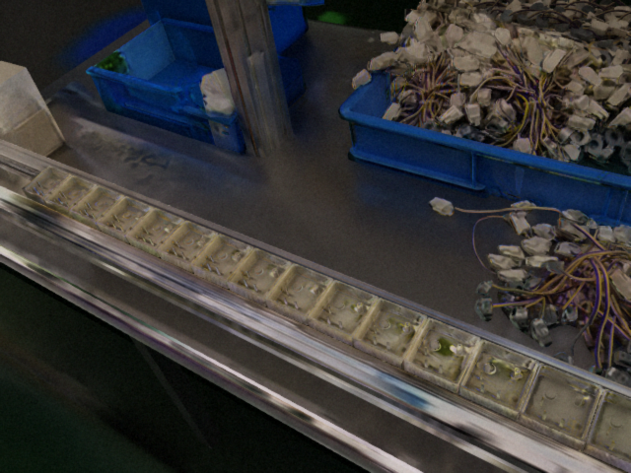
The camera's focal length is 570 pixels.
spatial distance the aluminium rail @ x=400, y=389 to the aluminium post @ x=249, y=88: 53.3cm
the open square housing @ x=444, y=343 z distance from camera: 52.9cm
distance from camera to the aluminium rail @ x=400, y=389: 50.6cm
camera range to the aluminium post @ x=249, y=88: 86.0cm
